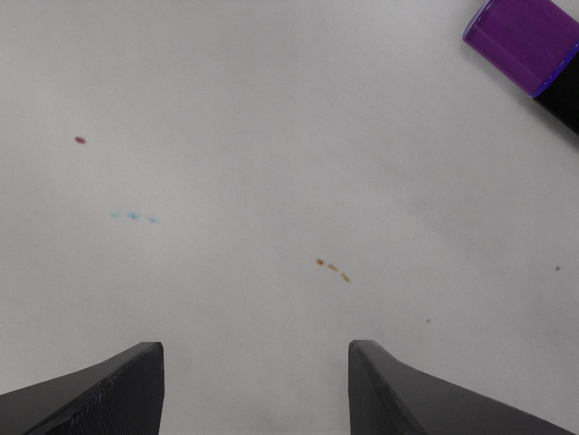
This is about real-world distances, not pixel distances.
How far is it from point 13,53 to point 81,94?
27 mm

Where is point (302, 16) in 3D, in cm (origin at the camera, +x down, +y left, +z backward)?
(-6.7, -0.4, -24.4)

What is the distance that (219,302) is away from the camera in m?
0.255

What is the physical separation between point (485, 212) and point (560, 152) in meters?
0.032

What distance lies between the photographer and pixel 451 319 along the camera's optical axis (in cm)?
25.1

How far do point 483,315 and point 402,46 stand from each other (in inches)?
3.78

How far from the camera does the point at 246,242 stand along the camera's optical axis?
252mm

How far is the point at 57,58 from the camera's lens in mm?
250

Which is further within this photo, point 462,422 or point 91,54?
point 91,54

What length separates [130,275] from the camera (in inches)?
10.06

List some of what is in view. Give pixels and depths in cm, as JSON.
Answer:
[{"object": "purple pen cap", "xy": [520, 29], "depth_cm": 22.5}]

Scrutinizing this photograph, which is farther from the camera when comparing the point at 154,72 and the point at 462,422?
the point at 154,72

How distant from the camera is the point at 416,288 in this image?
0.823 feet

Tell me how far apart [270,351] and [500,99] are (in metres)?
0.117

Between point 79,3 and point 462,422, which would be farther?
point 79,3

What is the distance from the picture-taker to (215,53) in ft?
0.809

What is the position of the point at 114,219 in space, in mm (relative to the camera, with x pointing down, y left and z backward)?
(1, 61, -254)

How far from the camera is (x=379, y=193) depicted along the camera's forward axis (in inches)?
9.78
